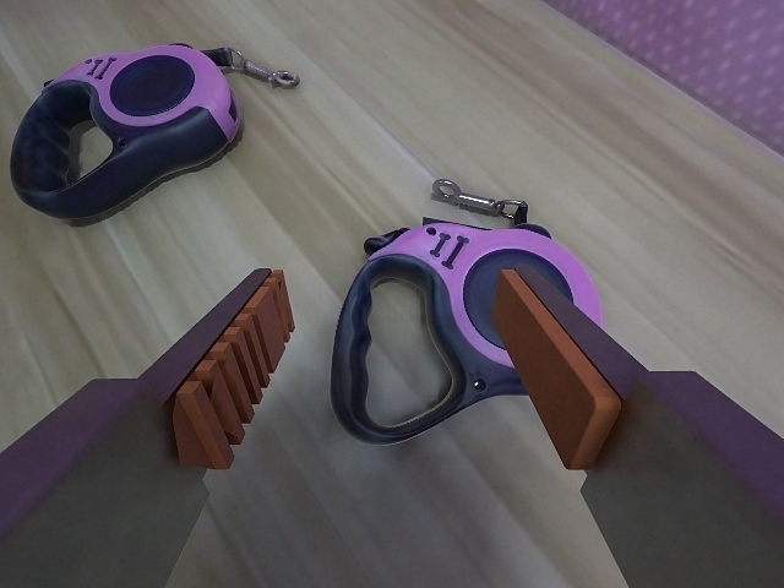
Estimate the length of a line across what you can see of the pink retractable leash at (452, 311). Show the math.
Physical size ≈ 12.9 cm
Edges: (334, 417), (546, 229)
Size in the image = √((546 - 334)² + (417 - 229)²) = 283 px
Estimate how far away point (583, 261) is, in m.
0.173
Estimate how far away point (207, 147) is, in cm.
18.4
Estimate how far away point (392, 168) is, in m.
0.194
